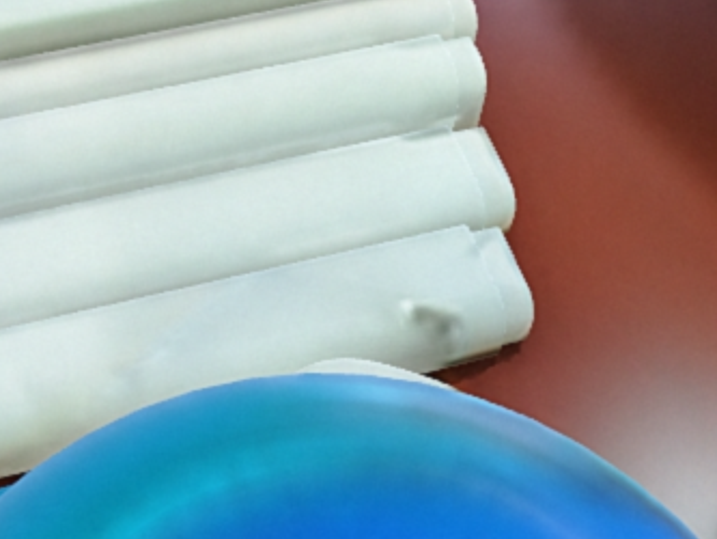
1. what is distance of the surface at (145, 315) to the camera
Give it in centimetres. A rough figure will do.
35 centimetres
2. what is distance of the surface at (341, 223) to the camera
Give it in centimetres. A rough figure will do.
37 centimetres
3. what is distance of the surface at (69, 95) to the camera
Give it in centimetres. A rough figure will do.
38 centimetres
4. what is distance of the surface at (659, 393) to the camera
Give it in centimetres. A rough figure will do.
37 centimetres
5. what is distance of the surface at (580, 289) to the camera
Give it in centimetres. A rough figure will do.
39 centimetres
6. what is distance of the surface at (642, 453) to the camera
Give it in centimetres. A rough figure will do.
36 centimetres
